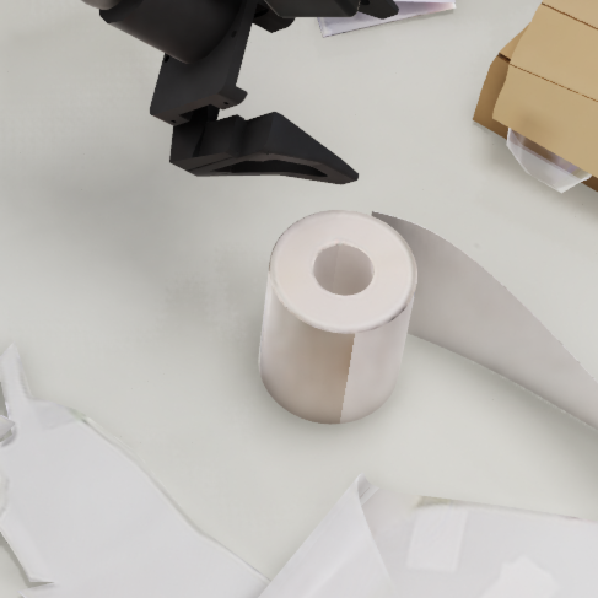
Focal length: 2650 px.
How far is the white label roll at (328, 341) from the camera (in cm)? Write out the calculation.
Real size ≈ 11.2 cm
Edge pixels: (313, 422), (355, 211)
Size in pixels = √((355 - 313)² + (422 - 211)²) = 215 px
Distance = focal length × real size / size in pixels = 2650 × 11.2 / 215 = 138.0 cm
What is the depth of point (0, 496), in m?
1.294
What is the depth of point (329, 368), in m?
1.301
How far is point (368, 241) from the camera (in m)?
1.306
